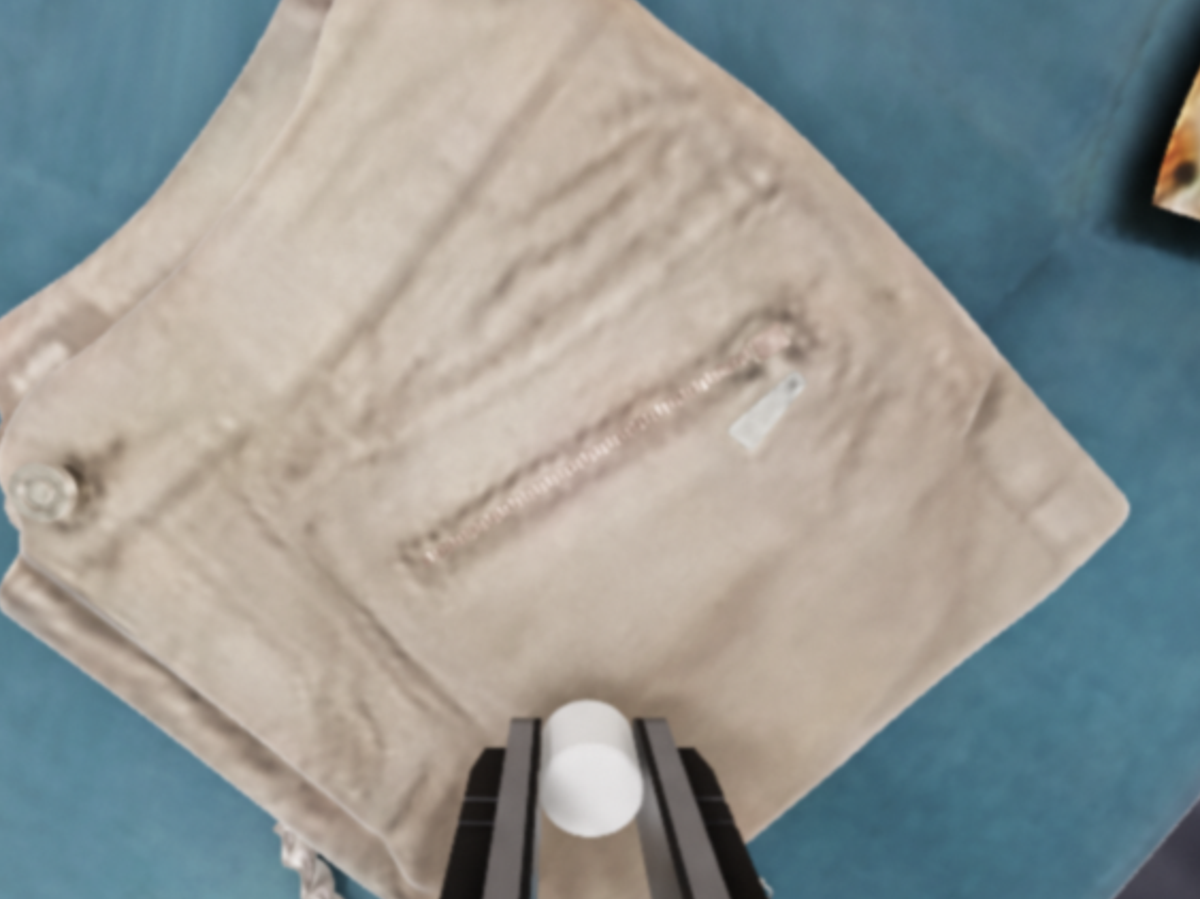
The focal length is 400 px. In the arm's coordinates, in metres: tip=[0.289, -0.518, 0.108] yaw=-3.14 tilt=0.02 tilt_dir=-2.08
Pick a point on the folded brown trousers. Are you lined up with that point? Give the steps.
Folded brown trousers: pixel (627, 363)
Spot straight below the gripper: (581, 700)
Gap right in the picture: about 0.011 m
Gap up in the picture: about 0.088 m
Picture right, in the arm's axes = (cos(yaw), sin(yaw)) = (cos(-3.14), sin(-3.14)) = (-1.000, -0.002)
Picture up, in the arm's axes = (-sin(yaw), cos(yaw)) = (0.002, -1.000)
Move = gap right * picture right + gap up * picture up = 0.011 * (-1.000, -0.002) + 0.088 * (0.002, -1.000) = (-0.011, -0.088) m
Target = tip + move = (0.289, -0.518) + (-0.011, -0.088) = (0.278, -0.606) m
Distance to move = sqrt((-0.011)^2 + (-0.088)^2) = 0.089 m
Lined up (within 0.02 m)? 0.089 >= 0.02, so no
